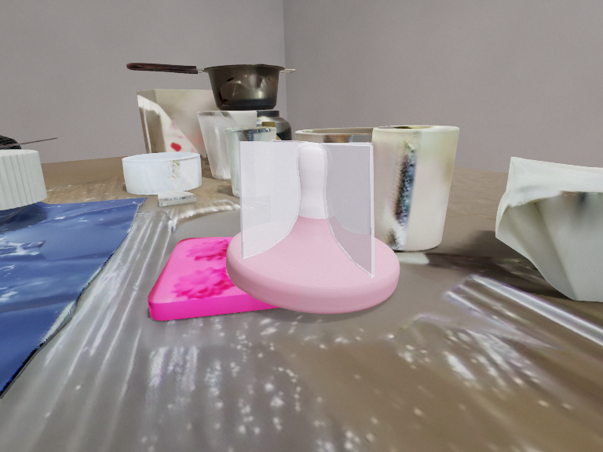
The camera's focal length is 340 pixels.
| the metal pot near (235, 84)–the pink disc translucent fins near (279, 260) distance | 46.6 centimeters. |
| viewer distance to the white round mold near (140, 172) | 38.6 centimeters. |
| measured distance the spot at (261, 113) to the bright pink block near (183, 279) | 45.6 centimeters. |
